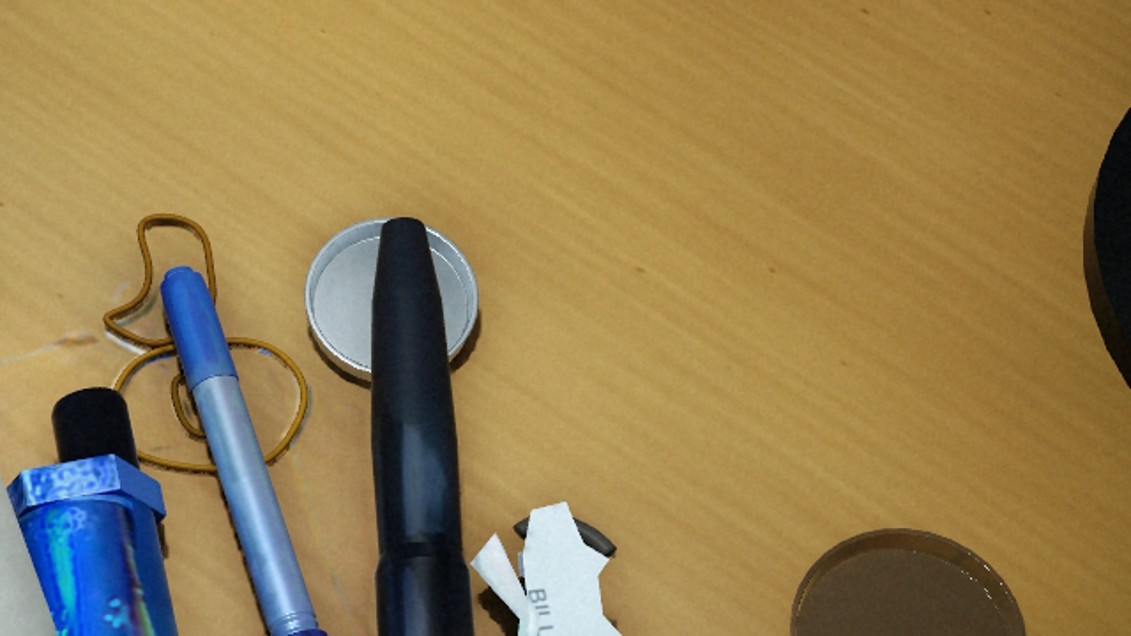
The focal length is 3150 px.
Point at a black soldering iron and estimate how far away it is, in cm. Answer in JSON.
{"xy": [417, 345], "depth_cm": 69.5}
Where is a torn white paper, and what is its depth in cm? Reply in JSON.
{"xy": [555, 566], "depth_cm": 66.3}
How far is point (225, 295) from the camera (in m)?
0.72
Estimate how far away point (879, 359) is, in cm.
72.9
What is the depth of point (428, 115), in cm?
75.6
